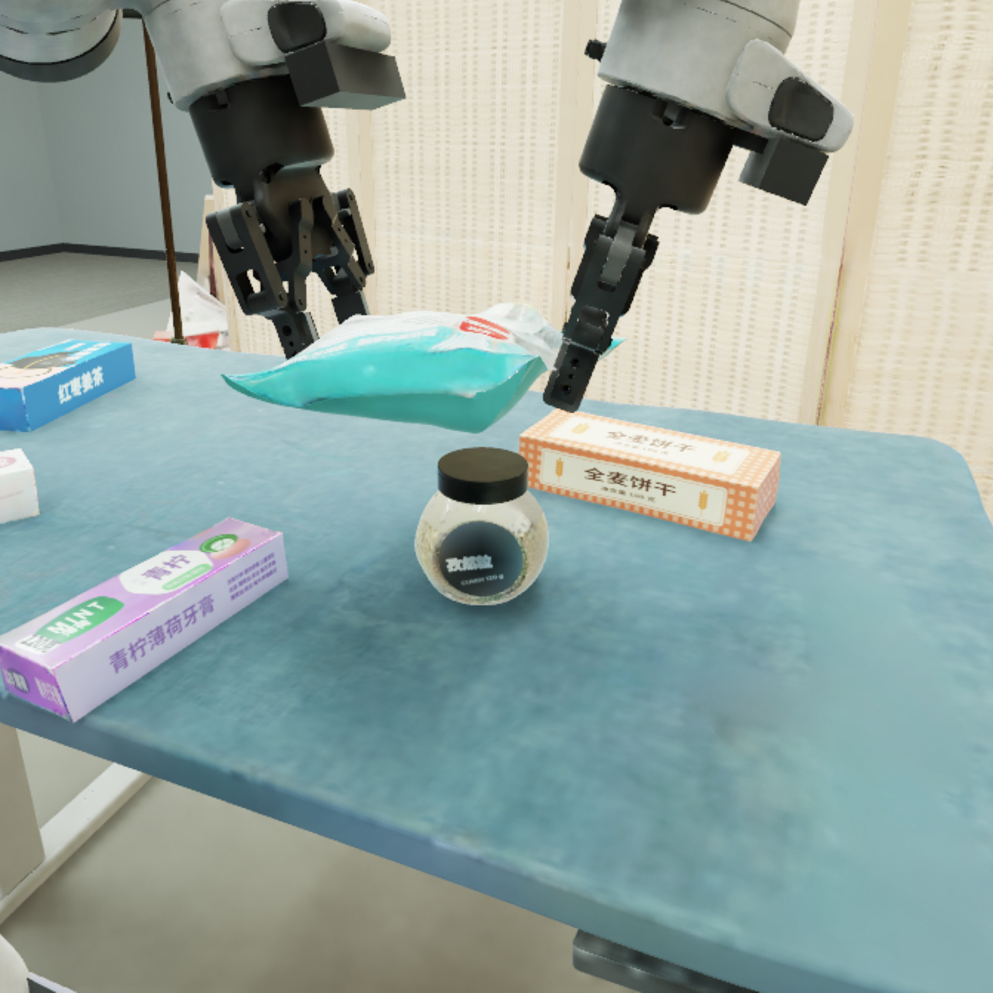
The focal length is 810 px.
Set the gripper width for the clear jar at pixel column 490, row 573: how wide is it? Use a full sentence.
=> The physical width of the clear jar at pixel column 490, row 573 comes out to 95 mm.
Find the distance between the purple toothpaste box at pixel column 157, row 620 and the camera. Use a full sentence.
=> The camera is separated from the purple toothpaste box at pixel column 157, row 620 by 504 mm.
Out of the clear jar at pixel column 490, row 573 and the orange biscuit box at pixel column 631, row 456, which one is the farther away? Use a full sentence.
=> Measured from the camera, the farther of the clear jar at pixel column 490, row 573 and the orange biscuit box at pixel column 631, row 456 is the orange biscuit box.
